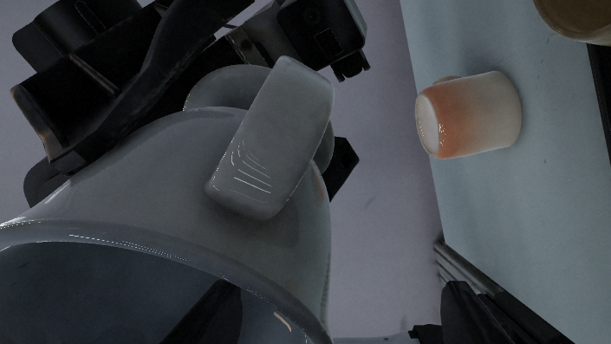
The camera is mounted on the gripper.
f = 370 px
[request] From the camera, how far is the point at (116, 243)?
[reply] approximately 66 mm
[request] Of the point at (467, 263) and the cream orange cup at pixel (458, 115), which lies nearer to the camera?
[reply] the cream orange cup at pixel (458, 115)
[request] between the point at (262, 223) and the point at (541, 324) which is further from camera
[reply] the point at (541, 324)
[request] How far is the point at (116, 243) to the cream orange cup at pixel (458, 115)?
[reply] approximately 348 mm
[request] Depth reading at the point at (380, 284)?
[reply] approximately 776 mm
